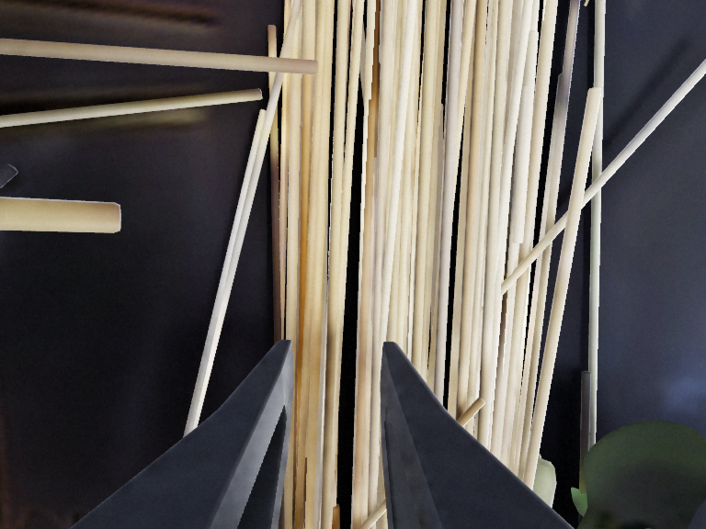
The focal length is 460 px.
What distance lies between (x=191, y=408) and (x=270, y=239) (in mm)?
52

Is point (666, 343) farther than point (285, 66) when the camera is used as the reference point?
Yes

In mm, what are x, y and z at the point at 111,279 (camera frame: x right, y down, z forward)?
(-67, 4, 128)

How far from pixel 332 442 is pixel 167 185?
83mm

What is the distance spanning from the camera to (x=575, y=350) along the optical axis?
13.3 centimetres

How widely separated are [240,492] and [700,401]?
0.456 ft

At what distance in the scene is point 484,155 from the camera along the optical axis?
0.116 m

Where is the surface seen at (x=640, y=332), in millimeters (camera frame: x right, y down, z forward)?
(83, 19, 132)

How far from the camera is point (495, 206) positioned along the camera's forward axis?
116 millimetres

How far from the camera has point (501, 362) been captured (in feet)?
0.423

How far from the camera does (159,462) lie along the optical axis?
2.38 inches

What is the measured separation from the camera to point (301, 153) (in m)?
0.120

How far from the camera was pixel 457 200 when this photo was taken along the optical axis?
0.413 feet

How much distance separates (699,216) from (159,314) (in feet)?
0.502

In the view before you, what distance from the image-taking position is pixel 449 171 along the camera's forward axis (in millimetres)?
115

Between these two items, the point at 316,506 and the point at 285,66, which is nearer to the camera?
the point at 285,66
